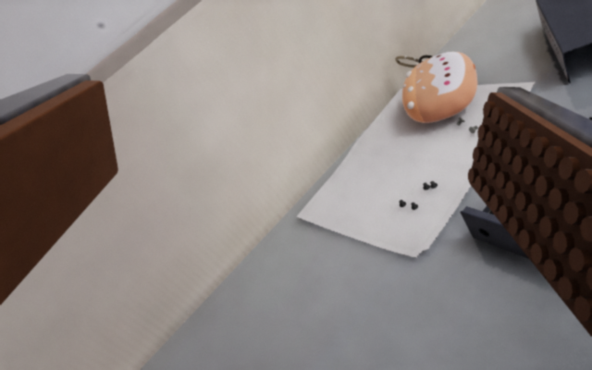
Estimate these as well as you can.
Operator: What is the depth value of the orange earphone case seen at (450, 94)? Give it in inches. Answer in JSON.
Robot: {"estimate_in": 13.0}
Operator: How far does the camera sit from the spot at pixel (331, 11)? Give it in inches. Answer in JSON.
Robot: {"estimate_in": 15.3}
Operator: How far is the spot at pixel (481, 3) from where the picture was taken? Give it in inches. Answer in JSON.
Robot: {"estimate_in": 19.3}
